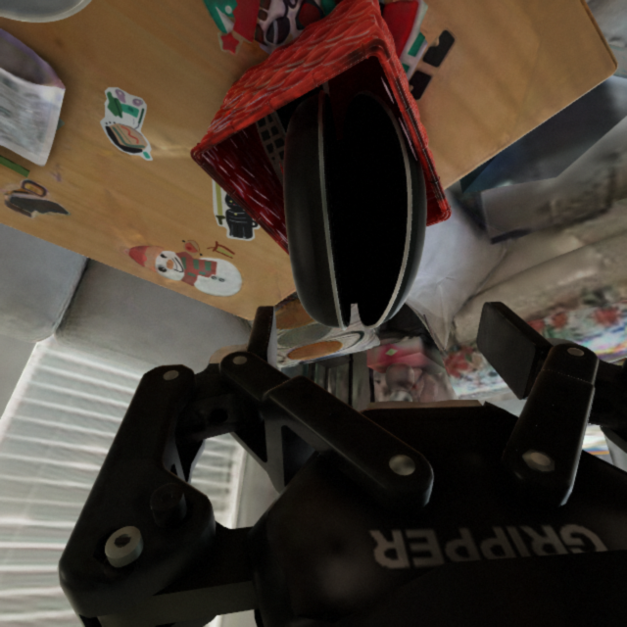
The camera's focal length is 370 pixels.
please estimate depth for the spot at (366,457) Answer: 7.1 cm.
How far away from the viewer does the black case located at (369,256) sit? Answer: 26.0 cm.
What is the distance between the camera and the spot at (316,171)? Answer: 21.1 cm.
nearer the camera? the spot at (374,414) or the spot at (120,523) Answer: The spot at (120,523).
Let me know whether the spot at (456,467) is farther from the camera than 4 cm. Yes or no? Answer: Yes.
